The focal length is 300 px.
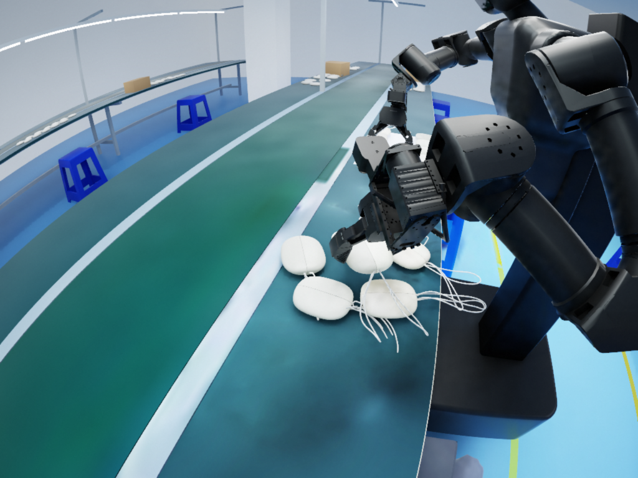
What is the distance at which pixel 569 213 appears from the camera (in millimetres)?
487

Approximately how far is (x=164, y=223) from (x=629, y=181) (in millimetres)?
905

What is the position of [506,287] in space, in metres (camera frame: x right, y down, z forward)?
(0.567, 0.146, 0.785)

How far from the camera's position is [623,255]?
0.761 feet

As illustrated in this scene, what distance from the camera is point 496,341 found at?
0.797 meters

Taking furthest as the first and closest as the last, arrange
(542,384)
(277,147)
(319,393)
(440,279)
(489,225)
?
(277,147)
(542,384)
(440,279)
(319,393)
(489,225)

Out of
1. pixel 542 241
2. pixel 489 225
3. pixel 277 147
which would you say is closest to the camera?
pixel 542 241

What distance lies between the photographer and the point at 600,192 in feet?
1.466

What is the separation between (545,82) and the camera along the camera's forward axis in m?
0.262

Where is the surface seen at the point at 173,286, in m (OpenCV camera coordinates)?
(-0.288, 0.094, 0.548)

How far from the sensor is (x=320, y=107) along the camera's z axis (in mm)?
1615

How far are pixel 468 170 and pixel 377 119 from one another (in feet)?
4.377

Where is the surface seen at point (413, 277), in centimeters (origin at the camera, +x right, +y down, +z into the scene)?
(18.9, 7.8, 58.2)

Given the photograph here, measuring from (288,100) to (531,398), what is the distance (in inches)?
77.02

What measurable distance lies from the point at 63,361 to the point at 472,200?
27.29 inches

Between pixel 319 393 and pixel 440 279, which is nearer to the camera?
pixel 319 393

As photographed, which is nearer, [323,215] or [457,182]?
[457,182]

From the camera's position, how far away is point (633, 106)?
0.610 feet

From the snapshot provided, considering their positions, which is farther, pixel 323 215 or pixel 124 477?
pixel 323 215

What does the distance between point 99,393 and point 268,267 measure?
39.8 centimetres

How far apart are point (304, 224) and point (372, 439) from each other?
49.2 cm

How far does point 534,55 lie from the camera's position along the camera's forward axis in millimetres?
259

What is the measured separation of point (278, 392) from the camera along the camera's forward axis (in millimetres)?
397
